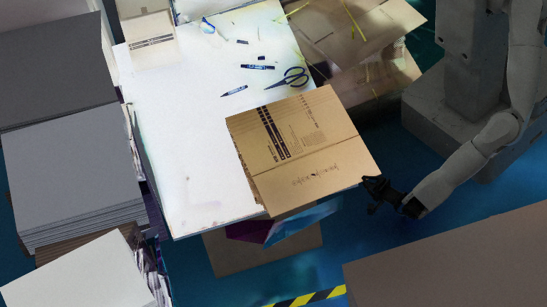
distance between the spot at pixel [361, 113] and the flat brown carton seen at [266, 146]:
71 centimetres.
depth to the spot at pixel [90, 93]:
353 centimetres.
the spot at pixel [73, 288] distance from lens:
325 centimetres.
